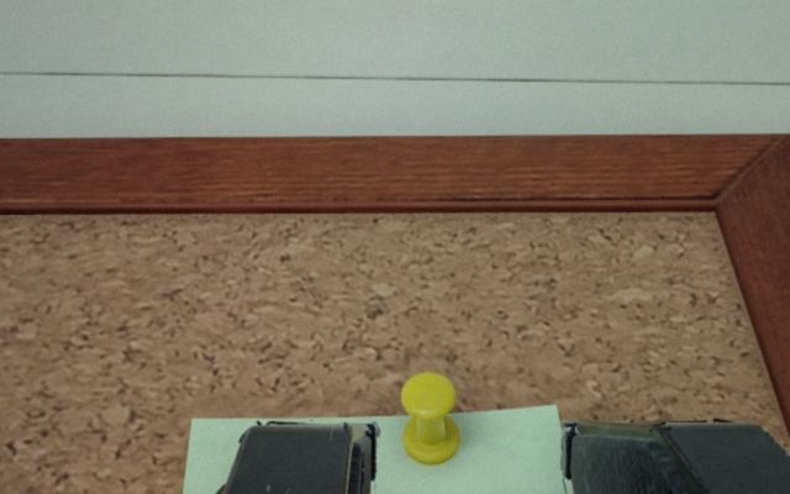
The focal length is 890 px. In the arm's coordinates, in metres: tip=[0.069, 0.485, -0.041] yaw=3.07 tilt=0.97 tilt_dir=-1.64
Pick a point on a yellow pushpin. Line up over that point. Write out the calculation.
Yellow pushpin: pixel (428, 401)
Where the gripper would land: below the picture
Gap right in the picture ≈ -0.004 m
Gap up in the picture ≈ 0.015 m
Picture right, in the arm's axes = (cos(yaw), sin(yaw)) = (cos(3.07), sin(3.07)) = (-0.997, 0.072)
Picture up, in the arm's axes = (-sin(yaw), cos(yaw)) = (-0.072, -0.997)
Move = gap right · picture right + gap up · picture up = -0.004 · (-0.997, 0.072) + 0.015 · (-0.072, -0.997) = (0.003, -0.015) m
Target = tip + move = (0.069, 0.485) + (0.003, -0.015) = (0.072, 0.470) m
Distance to move = √(0.003² + (-0.015)²) = 0.015 m
Lined up before the move (within 0.02 m)? 0.015 < 0.02, so yes
